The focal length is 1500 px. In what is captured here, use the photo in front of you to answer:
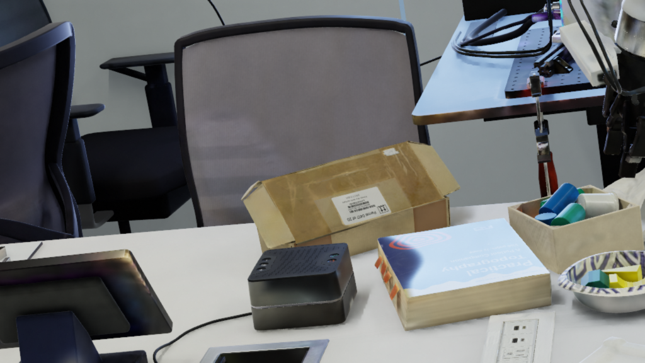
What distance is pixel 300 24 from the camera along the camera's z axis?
103.02 inches

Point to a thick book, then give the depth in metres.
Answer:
[421, 278], 1.912 metres

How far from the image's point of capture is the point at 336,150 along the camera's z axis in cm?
260.4

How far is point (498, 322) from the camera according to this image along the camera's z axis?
6.051ft

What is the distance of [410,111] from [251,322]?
67.7 cm

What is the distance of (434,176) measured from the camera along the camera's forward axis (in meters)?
2.244

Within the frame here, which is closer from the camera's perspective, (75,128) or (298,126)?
(298,126)

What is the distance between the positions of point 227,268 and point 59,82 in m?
1.150

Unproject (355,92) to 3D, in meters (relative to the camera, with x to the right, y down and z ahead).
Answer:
(0.057, -0.152, 2.592)

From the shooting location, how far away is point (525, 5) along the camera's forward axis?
2922mm

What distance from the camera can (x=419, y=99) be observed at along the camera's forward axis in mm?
2528

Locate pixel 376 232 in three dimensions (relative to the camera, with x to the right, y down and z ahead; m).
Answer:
(0.078, 0.074, 2.184)

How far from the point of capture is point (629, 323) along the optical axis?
178.6cm

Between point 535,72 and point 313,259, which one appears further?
point 535,72

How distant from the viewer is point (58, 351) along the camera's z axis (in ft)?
5.876

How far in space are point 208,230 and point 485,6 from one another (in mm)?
838

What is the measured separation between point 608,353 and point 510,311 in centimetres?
23.3

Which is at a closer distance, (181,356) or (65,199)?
(181,356)
